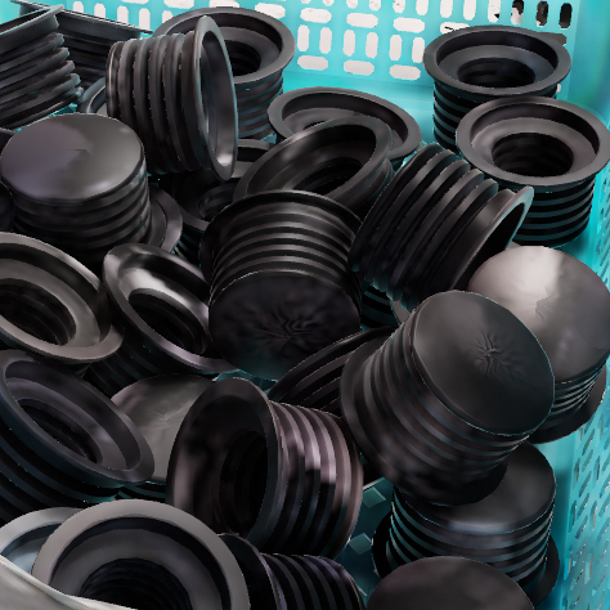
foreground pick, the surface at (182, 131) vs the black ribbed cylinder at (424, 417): black ribbed cylinder at (424, 417)
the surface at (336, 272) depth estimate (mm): 387
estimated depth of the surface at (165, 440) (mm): 379
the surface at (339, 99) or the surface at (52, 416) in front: surface at (52, 416)
